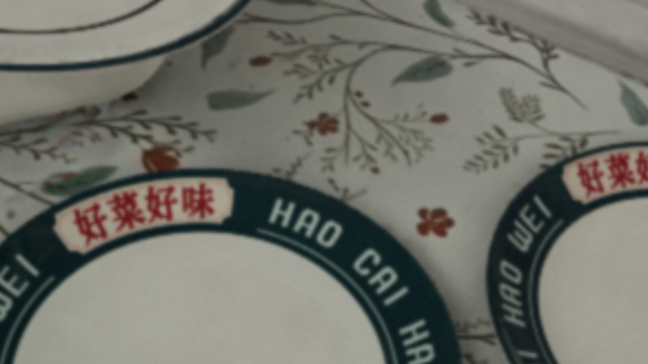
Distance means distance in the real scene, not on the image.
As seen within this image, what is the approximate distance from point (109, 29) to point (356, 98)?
0.713ft

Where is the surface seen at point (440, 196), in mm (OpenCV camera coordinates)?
(49, 6, 486)

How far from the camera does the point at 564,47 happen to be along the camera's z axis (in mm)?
562

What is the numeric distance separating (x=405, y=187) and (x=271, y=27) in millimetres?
116

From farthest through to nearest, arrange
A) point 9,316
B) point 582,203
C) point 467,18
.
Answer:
point 467,18
point 582,203
point 9,316

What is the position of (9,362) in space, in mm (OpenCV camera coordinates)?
(-108, 62, 401)

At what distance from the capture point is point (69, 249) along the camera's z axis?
17.12 inches

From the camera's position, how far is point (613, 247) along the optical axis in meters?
0.467

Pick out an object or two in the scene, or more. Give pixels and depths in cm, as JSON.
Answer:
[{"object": "white plate", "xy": [176, 325], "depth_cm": 42.2}]

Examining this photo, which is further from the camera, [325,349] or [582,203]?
[582,203]

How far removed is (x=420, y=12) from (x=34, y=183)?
8.26 inches

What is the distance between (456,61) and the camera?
0.548 metres

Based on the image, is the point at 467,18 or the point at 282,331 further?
the point at 467,18

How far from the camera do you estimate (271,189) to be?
0.457 m

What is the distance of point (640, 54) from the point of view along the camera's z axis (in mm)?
583

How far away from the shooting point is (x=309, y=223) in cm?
45.2

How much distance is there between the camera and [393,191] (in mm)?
486

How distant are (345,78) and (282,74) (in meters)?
0.029
